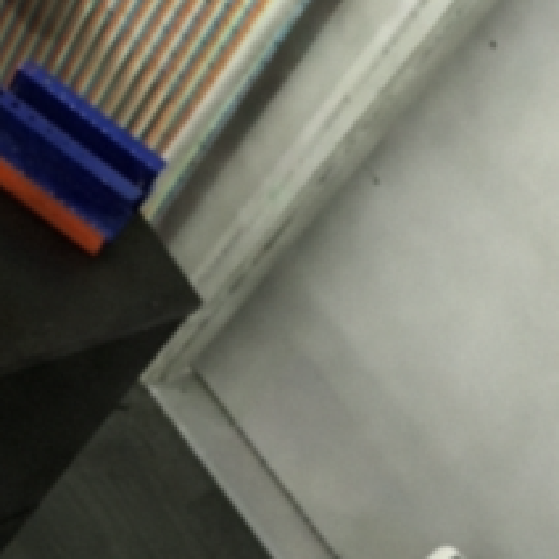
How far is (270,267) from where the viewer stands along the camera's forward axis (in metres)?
2.165

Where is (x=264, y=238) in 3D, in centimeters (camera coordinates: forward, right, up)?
(201.3, -2.8, 8.2)

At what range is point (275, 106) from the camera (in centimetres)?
190.3

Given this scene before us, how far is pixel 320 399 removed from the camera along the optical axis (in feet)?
7.205

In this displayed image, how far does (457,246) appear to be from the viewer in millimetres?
1890

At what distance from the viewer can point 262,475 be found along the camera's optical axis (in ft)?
7.652

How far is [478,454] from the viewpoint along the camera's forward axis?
1.986 meters

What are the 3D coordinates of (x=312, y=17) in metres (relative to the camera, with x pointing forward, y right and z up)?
(1.800, 0.059, 0.472)

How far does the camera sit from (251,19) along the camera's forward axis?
176.9 cm

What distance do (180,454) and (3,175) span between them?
1.289m

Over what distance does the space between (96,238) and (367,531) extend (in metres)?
1.332

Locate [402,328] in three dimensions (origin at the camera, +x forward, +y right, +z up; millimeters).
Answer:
(2017, 244, -95)

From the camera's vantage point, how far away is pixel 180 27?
6.147ft

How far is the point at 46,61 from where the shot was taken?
6.959 ft
